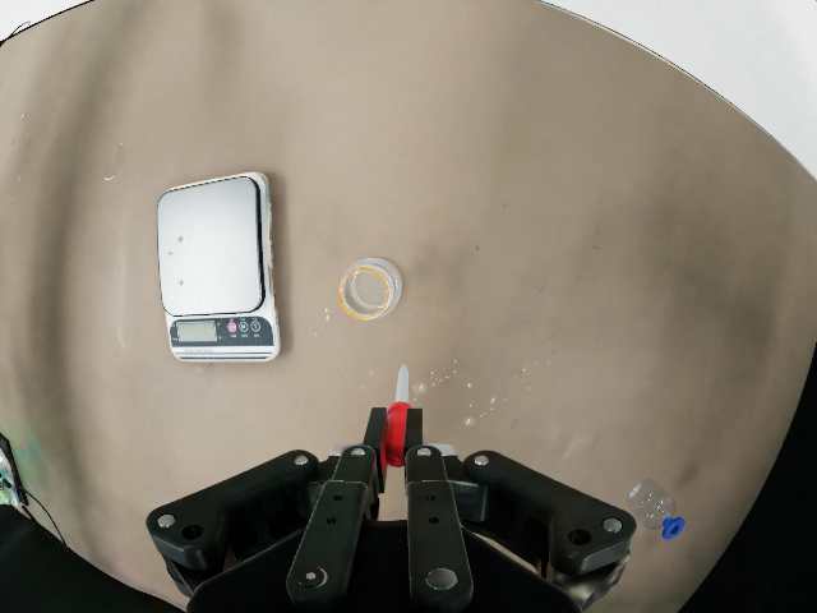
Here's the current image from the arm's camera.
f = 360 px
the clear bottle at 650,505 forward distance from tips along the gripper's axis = 18.0 cm
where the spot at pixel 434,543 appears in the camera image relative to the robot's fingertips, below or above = Below
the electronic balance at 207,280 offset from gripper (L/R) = 21.2 cm left
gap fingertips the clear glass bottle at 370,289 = 23.2 cm
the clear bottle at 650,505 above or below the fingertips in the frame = Below
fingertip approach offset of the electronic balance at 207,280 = 19.5 cm
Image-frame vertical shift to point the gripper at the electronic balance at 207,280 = Up
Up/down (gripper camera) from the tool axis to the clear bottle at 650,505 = Down
